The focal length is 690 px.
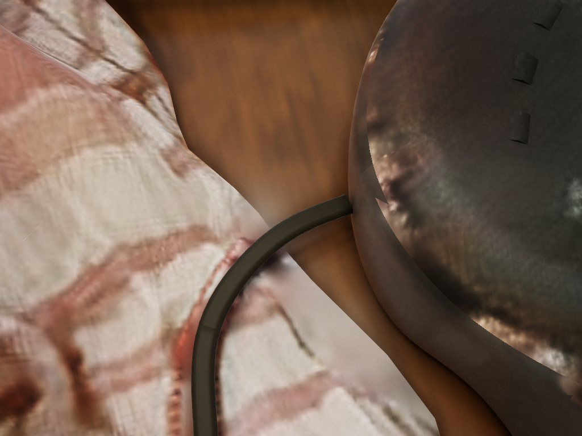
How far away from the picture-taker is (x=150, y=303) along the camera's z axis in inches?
7.06

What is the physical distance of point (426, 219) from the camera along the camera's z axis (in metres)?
0.161

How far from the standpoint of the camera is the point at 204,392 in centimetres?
17.1

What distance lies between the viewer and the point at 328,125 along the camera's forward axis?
8.75 inches

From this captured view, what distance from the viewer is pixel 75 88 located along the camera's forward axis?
0.183 metres

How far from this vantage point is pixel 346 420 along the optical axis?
0.175 metres

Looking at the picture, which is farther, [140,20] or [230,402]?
[140,20]

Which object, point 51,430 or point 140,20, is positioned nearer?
point 51,430

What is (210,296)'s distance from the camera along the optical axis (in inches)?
7.17

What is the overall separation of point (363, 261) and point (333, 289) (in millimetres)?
13

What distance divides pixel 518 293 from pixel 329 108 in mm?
95

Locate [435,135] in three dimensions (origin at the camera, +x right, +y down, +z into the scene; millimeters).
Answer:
(34, -20, 166)

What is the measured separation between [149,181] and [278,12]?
86 mm

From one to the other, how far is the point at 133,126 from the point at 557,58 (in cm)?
11.3

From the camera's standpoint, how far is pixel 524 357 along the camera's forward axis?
155mm

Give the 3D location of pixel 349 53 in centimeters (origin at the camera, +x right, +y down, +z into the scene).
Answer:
(2.0, -5.5, 23.3)

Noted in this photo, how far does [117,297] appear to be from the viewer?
0.177 metres

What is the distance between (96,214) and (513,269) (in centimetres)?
10.4

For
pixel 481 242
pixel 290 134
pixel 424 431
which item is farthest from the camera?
pixel 290 134

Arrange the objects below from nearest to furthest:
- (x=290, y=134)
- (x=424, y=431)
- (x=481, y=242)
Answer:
(x=481, y=242) → (x=424, y=431) → (x=290, y=134)

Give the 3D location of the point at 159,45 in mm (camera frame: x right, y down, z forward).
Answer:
(-44, -57, 231)

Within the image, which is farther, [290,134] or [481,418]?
[290,134]
